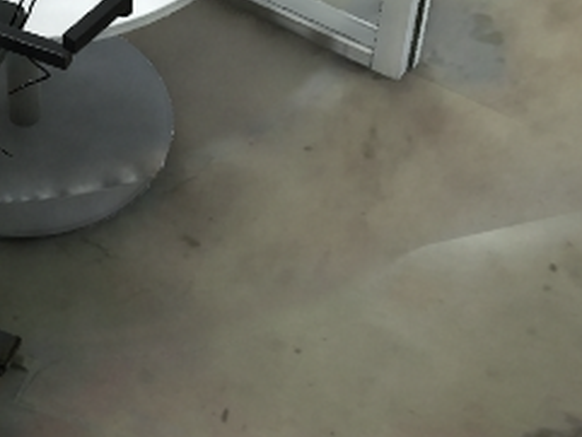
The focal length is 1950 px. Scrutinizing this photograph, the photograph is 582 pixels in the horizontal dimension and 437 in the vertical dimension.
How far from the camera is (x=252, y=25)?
4.13 meters

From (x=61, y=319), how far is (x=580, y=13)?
4.426ft

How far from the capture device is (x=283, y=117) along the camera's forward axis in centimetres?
397.8

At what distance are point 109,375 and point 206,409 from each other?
189 millimetres

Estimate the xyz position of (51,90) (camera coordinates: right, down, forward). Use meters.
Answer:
(-0.483, -0.260, 3.939)

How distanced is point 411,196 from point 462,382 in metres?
0.44

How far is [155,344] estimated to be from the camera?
3612 mm

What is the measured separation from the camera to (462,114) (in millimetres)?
4018

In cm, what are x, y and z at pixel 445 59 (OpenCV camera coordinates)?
(32.0, -33.1, 410.9)

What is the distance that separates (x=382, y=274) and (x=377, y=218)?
13.4 centimetres

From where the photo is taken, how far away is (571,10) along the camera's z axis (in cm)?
422.2

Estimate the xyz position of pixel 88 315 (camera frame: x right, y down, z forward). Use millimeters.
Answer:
(-379, 181, 3640)

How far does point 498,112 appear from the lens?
402.9cm

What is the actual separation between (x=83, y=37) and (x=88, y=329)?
1366mm

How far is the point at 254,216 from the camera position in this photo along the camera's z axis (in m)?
3.81

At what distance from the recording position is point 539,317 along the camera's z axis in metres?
3.72

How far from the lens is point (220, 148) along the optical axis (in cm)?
391.4
